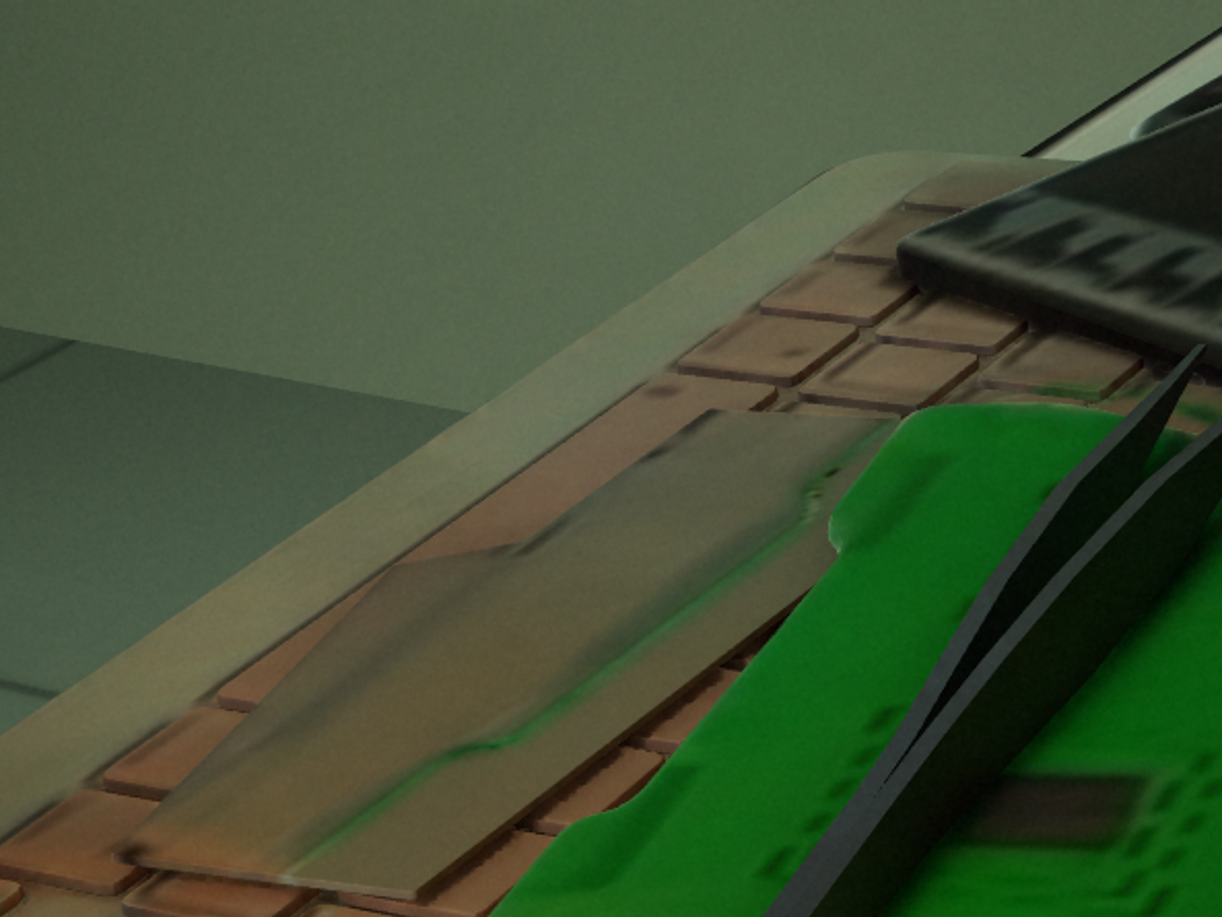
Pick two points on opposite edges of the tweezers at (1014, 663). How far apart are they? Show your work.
Physical size ≈ 1.2 cm
Endpoints: (960, 622), (1065, 703)
Size in the image = √((1065 - 960)² + (703 - 622)²) = 133 px
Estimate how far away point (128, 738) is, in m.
0.43
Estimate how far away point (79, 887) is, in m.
0.40
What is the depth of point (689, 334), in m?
0.51
